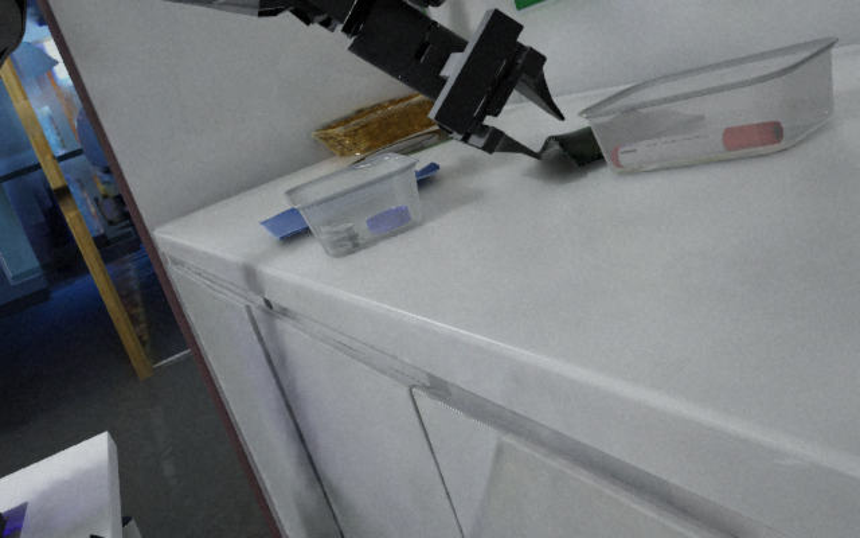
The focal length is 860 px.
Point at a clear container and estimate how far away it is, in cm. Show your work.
Location: (758, 86)
Opposite edges: (598, 142), (832, 86)
Apparent size = sqrt((832 - 598)^2 + (142 - 86)^2) = 241 px
Physical size: about 16.3 cm
Distance from the camera = focal length * physical size / apparent size = 860 * 16.3 / 241 = 58.2 cm
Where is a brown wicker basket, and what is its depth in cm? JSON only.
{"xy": [401, 112], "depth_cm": 152.8}
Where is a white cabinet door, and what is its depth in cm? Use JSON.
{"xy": [212, 315], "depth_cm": 124.0}
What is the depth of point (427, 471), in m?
0.605
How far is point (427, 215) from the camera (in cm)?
77.6
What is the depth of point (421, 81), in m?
0.696
